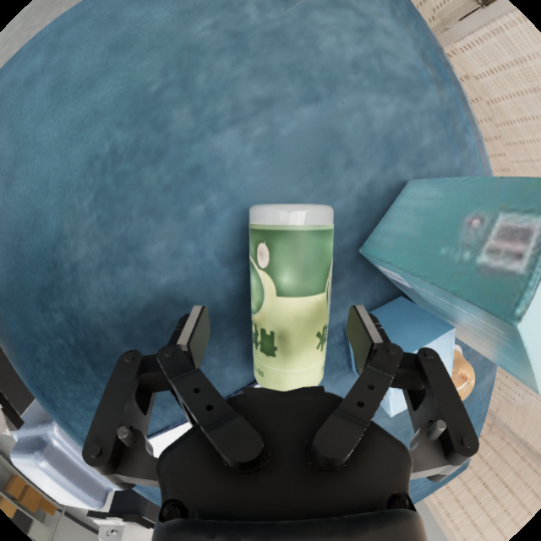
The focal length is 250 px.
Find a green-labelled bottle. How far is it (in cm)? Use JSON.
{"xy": [303, 238], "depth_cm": 14.9}
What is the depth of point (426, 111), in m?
0.196
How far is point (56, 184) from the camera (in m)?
0.167
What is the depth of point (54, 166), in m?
0.162
